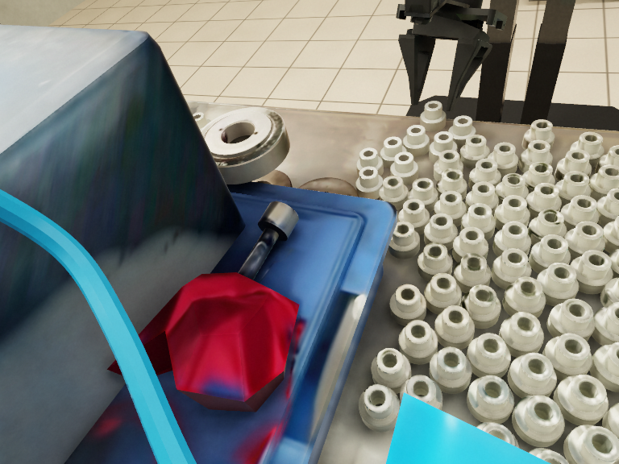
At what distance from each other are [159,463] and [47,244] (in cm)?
9.4

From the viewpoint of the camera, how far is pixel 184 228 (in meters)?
0.297

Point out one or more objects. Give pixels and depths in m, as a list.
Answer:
- blue hose (120, 327): 0.160 m
- steel bush (538, 368): 0.297 m

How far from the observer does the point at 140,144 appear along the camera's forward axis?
0.825 ft

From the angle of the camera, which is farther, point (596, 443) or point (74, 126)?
point (596, 443)

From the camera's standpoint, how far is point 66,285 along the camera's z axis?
0.229m

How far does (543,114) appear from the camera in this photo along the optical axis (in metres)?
0.918

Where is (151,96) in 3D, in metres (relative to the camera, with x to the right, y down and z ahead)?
(-0.092, -0.079, 0.251)

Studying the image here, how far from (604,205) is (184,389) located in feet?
1.214

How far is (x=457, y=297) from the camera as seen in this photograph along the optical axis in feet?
1.136

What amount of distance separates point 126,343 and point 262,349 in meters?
0.101

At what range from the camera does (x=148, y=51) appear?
24.5 centimetres

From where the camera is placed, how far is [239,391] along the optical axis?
23.0cm

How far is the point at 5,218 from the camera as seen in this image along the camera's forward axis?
16.2 centimetres

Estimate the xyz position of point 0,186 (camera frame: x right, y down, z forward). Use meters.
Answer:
(-0.137, -0.020, 0.191)

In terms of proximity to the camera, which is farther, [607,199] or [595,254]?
[607,199]

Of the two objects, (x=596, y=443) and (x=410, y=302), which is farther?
(x=410, y=302)

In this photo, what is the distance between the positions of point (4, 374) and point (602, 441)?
13.24 inches
